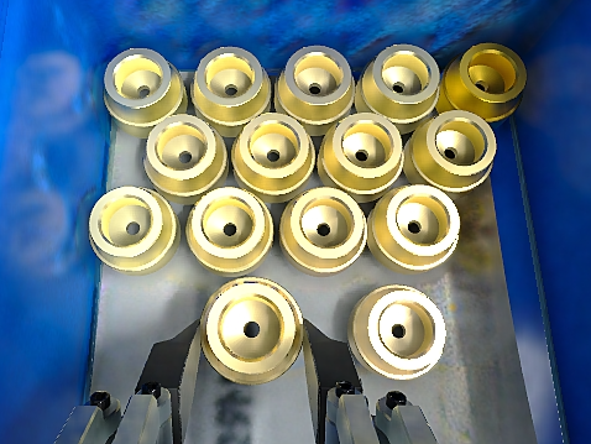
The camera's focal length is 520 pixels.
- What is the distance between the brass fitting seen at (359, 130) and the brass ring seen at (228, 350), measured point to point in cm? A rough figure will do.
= 12
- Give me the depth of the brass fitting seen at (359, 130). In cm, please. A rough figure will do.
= 25
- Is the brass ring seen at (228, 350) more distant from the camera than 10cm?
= yes
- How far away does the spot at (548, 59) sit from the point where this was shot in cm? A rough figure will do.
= 25
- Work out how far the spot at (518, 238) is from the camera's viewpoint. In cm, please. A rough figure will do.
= 26
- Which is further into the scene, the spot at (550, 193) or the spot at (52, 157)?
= spot at (550, 193)
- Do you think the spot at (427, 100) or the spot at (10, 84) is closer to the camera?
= spot at (10, 84)
